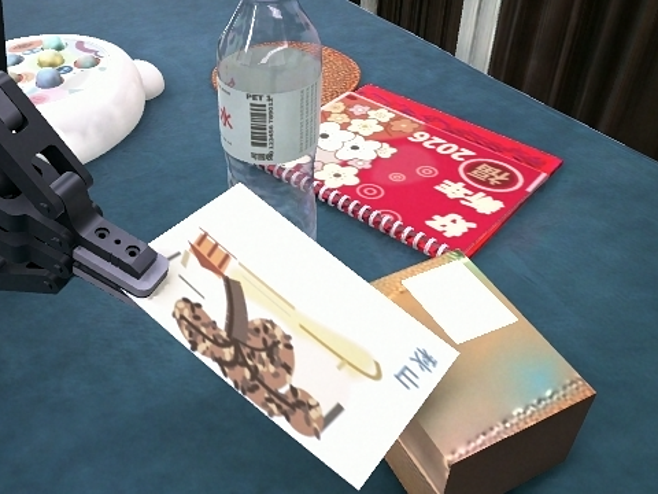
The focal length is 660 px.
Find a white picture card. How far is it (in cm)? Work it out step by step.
Position in the image: (331, 393)
Edges: (165, 232), (408, 421)
Size in the image = √((408 - 165)² + (421 - 232)²) = 308 px
Actual size ≈ 14.0 cm
Depth = focal length · actual size / size in the image = 660 · 14.0 / 308 = 30.0 cm
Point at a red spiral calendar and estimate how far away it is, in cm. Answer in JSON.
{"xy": [433, 176], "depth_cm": 54.2}
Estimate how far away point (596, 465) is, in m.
0.354
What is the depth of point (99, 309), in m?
0.449
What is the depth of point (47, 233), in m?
0.285
